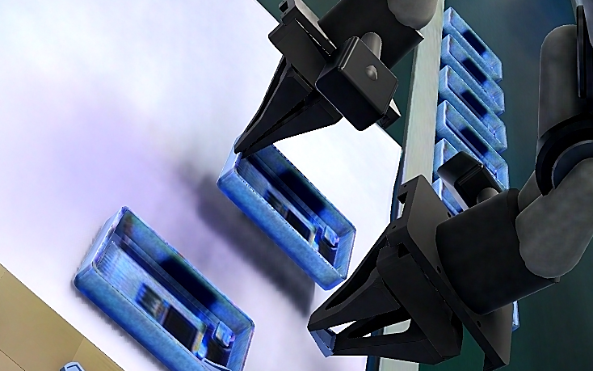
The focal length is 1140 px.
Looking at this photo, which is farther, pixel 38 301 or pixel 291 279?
pixel 291 279

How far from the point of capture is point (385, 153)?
43.66 inches

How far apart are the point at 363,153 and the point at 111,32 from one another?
1.032ft

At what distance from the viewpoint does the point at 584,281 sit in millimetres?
1365

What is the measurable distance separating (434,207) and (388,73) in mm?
96

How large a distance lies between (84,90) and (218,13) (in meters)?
0.27

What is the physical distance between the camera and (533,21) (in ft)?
6.90

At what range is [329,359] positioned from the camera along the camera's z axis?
789 millimetres

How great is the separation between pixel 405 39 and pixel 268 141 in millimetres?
114

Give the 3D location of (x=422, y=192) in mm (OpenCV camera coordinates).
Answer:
(71, 4, 638)

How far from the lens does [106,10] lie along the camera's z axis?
853 mm

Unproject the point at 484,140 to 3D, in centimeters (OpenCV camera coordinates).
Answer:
(22.1, -5.3, 133.8)

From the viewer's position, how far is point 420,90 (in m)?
1.30

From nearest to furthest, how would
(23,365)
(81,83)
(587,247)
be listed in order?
1. (23,365)
2. (81,83)
3. (587,247)

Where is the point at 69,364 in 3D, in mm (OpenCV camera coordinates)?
(-116, 91, 582)

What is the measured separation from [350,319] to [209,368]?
0.09 m

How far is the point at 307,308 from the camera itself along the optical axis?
2.654ft

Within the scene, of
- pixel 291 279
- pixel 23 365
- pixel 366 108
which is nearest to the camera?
pixel 23 365

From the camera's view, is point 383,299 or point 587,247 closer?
point 383,299

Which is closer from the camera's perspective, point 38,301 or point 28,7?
point 38,301

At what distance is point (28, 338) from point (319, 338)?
0.18 meters

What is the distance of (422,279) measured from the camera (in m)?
0.61

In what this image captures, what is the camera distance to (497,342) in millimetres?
629
